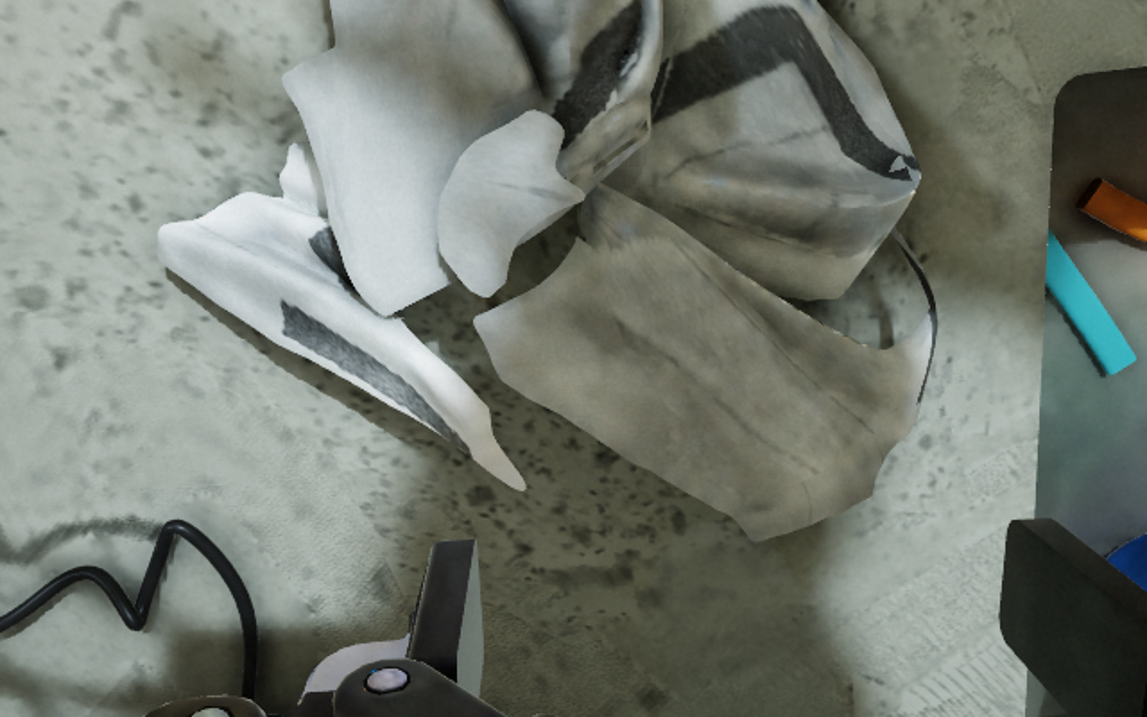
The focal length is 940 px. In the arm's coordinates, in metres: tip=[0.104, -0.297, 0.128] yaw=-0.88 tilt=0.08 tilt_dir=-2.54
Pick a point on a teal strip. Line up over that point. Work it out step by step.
Teal strip: pixel (1069, 284)
Spot straight below the gripper: (663, 363)
Offset right in the picture ≈ 0.220 m
Offset up in the picture ≈ -0.033 m (measured in the arm's xy plane; from this camera angle, the point appears above the landing spot)
Picture right, in the arm's axes = (cos(yaw), sin(yaw)) = (cos(-0.88), sin(-0.88)) = (0.637, -0.771)
Picture up, in the arm's axes = (-sin(yaw), cos(yaw)) = (0.771, 0.637)
Move = offset right × picture right + offset up × picture up = 0.220 × (0.637, -0.771) + (-0.033) × (0.771, 0.637) = (0.115, -0.191) m
Target = tip + move = (0.104, -0.297) + (0.115, -0.191) = (0.219, -0.488) m
Length of the move = √(0.115² + (-0.191)²) = 0.223 m
Lined up to begin with (within 0.02 m)? 0.223 ≥ 0.02, so no
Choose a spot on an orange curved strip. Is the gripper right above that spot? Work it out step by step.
Orange curved strip: pixel (1097, 203)
Spot straight below the gripper: (663, 363)
Offset right in the picture ≈ 0.227 m
Offset up in the picture ≈ 0.007 m
Picture right, in the arm's axes = (cos(yaw), sin(yaw)) = (cos(-0.88), sin(-0.88)) = (0.637, -0.771)
Picture up, in the arm's axes = (-sin(yaw), cos(yaw)) = (0.771, 0.637)
Move = offset right × picture right + offset up × picture up = 0.227 × (0.637, -0.771) + 0.007 × (0.771, 0.637) = (0.150, -0.171) m
Target = tip + move = (0.104, -0.297) + (0.150, -0.171) = (0.254, -0.468) m
Length of the move = √(0.150² + (-0.171)²) = 0.227 m
Lined up (within 0.02 m)? 0.227 ≥ 0.02, so no
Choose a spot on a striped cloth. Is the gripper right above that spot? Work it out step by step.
Striped cloth: pixel (696, 198)
Spot straight below the gripper: (663, 363)
Offset right in the picture ≈ 0.012 m
Offset up in the picture ≈ 0.042 m
Picture right, in the arm's axes = (cos(yaw), sin(yaw)) = (cos(-0.88), sin(-0.88)) = (0.637, -0.771)
Picture up, in the arm's axes = (-sin(yaw), cos(yaw)) = (0.771, 0.637)
Move = offset right × picture right + offset up × picture up = 0.012 × (0.637, -0.771) + 0.042 × (0.771, 0.637) = (0.040, 0.018) m
Target = tip + move = (0.104, -0.297) + (0.040, 0.018) = (0.144, -0.279) m
Length of the move = √(0.040² + 0.018²) = 0.044 m
Lined up (within 0.02 m)? 0.044 ≥ 0.02, so no
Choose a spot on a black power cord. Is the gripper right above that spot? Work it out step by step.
Black power cord: pixel (206, 547)
Spot straight below the gripper: (663, 363)
Offset right in the picture ≈ -0.154 m
Offset up in the picture ≈ -0.076 m
Picture right, in the arm's axes = (cos(yaw), sin(yaw)) = (cos(-0.88), sin(-0.88)) = (0.637, -0.771)
Picture up, in the arm's axes = (-sin(yaw), cos(yaw)) = (0.771, 0.637)
Move = offset right × picture right + offset up × picture up = -0.154 × (0.637, -0.771) + (-0.076) × (0.771, 0.637) = (-0.157, 0.070) m
Target = tip + move = (0.104, -0.297) + (-0.157, 0.070) = (-0.053, -0.227) m
Length of the move = √((-0.157)² + 0.070²) = 0.172 m
Lined up (within 0.02 m)? 0.172 ≥ 0.02, so no
